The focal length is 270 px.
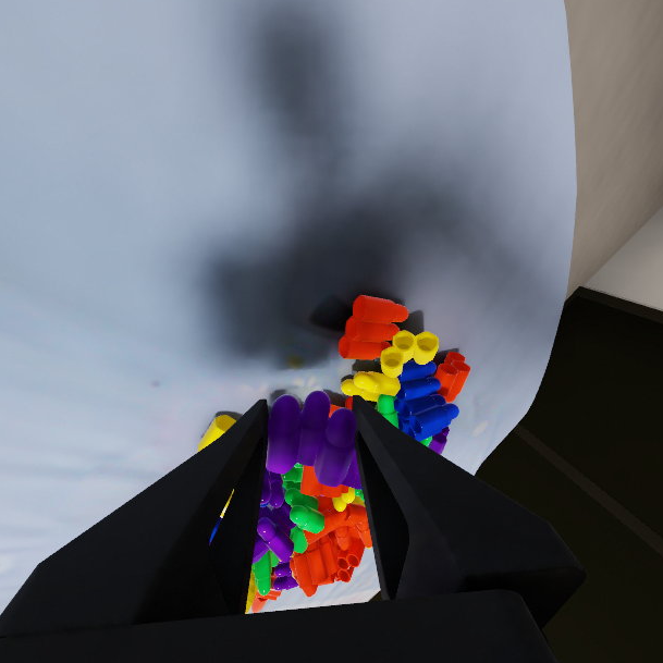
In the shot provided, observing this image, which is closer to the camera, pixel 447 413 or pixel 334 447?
pixel 334 447

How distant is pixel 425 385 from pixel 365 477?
0.409 ft

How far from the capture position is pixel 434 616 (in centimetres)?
3.2

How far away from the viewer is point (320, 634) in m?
0.031

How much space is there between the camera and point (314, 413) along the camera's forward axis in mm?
109

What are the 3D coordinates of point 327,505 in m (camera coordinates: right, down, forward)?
(-0.004, 0.164, 0.227)

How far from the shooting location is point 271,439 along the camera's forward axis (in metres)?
0.107

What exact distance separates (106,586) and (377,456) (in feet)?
0.199

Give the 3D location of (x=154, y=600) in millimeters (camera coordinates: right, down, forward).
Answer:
(-24, 38, 34)

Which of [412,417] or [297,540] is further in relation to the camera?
[297,540]

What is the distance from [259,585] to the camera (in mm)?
222

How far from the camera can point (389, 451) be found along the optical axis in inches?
2.59

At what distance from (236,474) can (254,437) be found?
0.018m

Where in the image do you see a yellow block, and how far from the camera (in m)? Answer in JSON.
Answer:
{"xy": [367, 387], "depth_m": 0.182}

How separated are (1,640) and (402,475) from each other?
61 millimetres

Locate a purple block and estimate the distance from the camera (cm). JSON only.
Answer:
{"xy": [294, 443], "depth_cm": 11.1}

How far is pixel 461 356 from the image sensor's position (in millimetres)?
233

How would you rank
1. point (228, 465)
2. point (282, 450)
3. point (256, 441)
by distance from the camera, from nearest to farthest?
point (228, 465) < point (256, 441) < point (282, 450)

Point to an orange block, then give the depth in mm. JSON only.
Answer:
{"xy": [453, 382], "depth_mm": 212}

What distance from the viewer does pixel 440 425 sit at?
0.187 m
